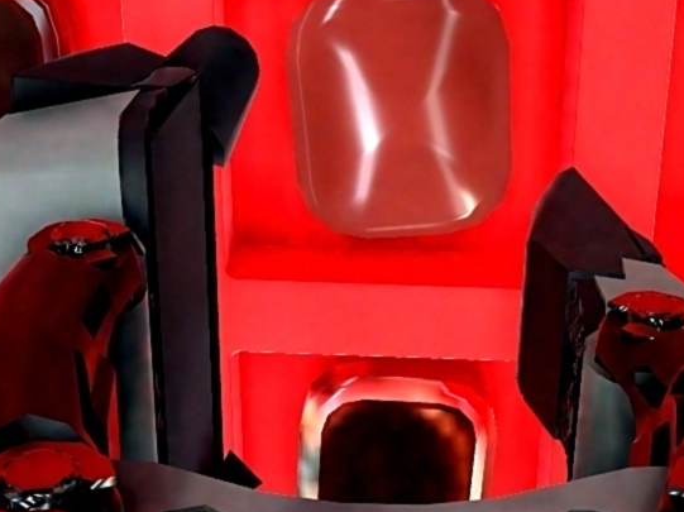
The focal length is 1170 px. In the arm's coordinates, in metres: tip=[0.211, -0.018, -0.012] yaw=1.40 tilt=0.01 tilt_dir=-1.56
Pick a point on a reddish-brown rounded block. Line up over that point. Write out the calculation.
Reddish-brown rounded block: at (427, 151)
Where the gripper would land: (381, 180)
Error right in the image ≈ 0.006 m
Error up in the image ≈ 0.005 m
Image right, in the arm's axes = (cos(yaw), sin(yaw)) = (cos(1.40), sin(1.40)) = (0.170, 0.985)
Image up, in the arm's axes = (-sin(yaw), cos(yaw)) = (-0.985, 0.170)
Move = error right × image right + error up × image up = 0.006 × (0.170, 0.985) + 0.005 × (-0.985, 0.170) = (-0.004, 0.007) m
Target = tip + move = (0.211, -0.018) + (-0.004, 0.007) = (0.207, -0.011) m
Distance to move = √((-0.004)² + 0.007²) = 0.008 m
Lined up already (within 0.02 m)? 0.008 < 0.02, so yes
